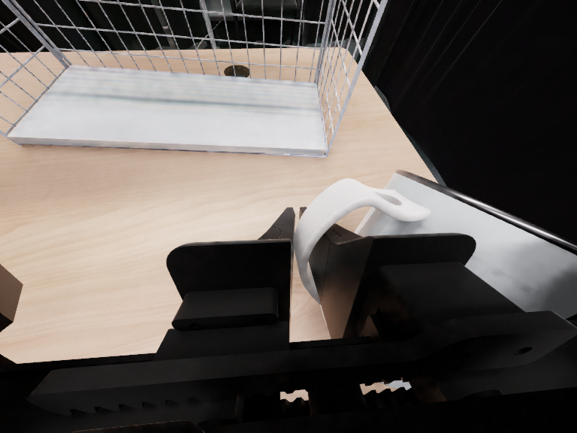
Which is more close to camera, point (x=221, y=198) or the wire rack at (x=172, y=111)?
Point (x=221, y=198), it seems.
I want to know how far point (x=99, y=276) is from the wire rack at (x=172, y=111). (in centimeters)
It comes to 22.0 cm.
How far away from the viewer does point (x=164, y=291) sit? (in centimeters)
It's 16.0 cm away.
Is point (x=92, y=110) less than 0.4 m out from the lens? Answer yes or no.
yes
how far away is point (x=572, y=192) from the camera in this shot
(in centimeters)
The depth is 53.7 cm.
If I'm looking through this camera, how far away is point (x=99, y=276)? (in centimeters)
I'd say 16.1 cm.
